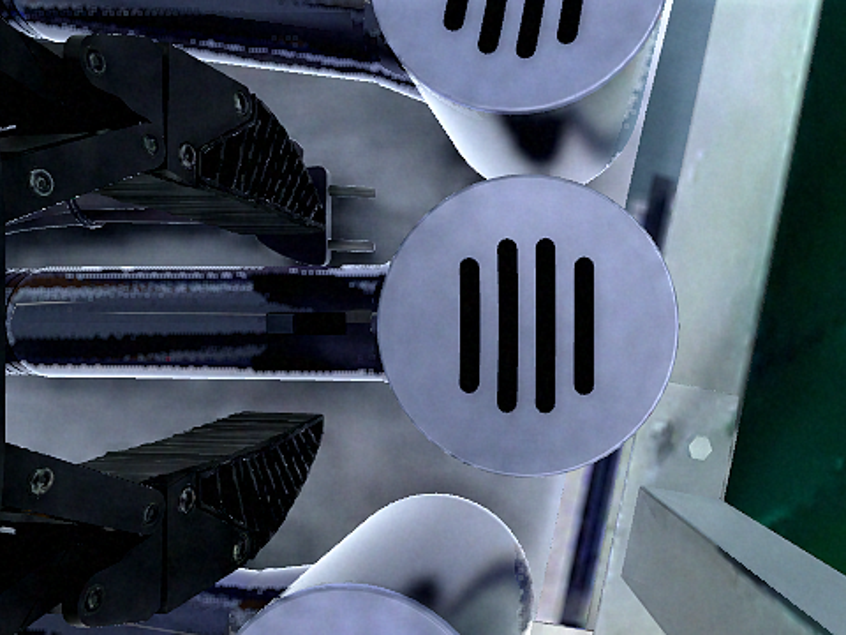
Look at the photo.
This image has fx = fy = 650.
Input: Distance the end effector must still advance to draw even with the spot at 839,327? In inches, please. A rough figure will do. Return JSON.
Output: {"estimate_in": 5}
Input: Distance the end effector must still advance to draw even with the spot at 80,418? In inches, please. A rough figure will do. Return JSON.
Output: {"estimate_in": 1}
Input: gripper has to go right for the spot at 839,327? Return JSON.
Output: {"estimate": true}
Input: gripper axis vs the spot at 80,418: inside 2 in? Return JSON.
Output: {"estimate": false}
